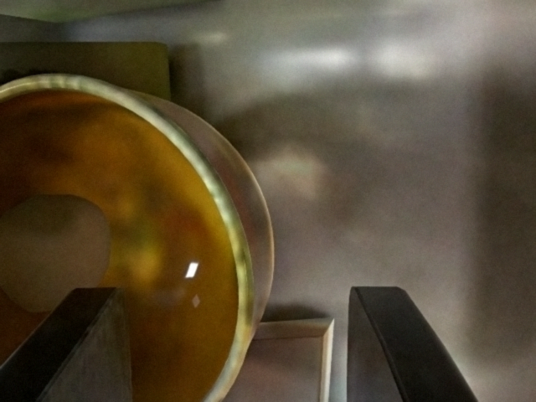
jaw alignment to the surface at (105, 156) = left by 3.3 centimeters, then up by 1.8 centimeters
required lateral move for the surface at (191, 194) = left
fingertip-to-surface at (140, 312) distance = 6.6 centimeters
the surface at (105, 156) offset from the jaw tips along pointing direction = 5.9 centimeters
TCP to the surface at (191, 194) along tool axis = 5.6 centimeters
